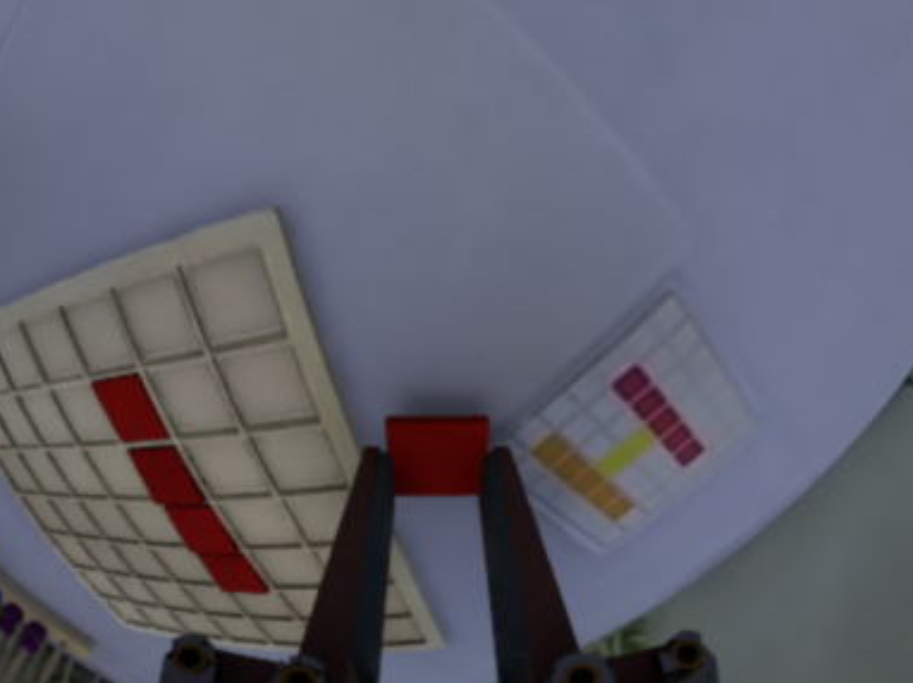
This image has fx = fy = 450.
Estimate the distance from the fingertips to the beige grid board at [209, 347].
about 77 millimeters

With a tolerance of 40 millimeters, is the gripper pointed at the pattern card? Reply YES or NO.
NO

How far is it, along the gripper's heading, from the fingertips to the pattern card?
about 23 millimeters

